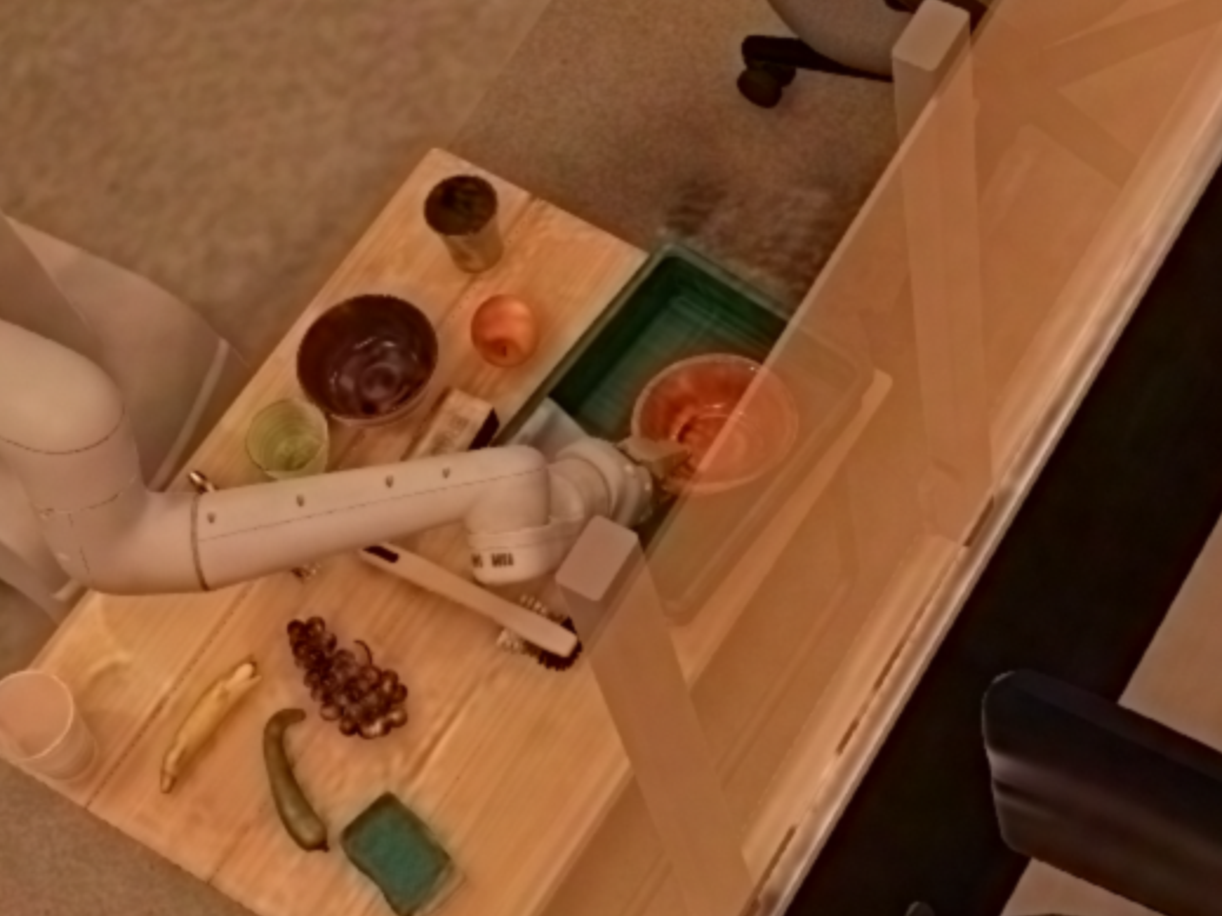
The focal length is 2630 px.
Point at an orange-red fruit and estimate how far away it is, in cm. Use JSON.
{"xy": [507, 319], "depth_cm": 266.5}
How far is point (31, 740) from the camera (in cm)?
257.2
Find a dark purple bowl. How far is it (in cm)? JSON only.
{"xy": [387, 363], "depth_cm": 273.6}
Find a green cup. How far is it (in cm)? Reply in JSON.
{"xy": [288, 422], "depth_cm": 269.2}
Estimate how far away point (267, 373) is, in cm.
275.7
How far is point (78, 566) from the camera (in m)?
2.325
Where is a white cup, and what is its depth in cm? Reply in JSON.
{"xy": [55, 728], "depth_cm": 259.2}
